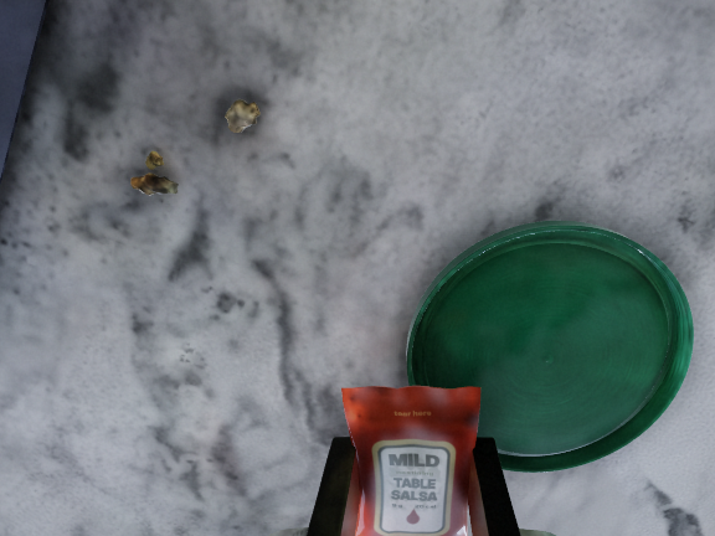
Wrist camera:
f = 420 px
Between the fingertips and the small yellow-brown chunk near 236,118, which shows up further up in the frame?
the small yellow-brown chunk near 236,118
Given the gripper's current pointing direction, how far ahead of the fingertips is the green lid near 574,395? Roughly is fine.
2 cm
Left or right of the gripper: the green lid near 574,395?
right
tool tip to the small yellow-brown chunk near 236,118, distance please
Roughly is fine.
10 cm
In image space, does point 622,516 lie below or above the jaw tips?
below
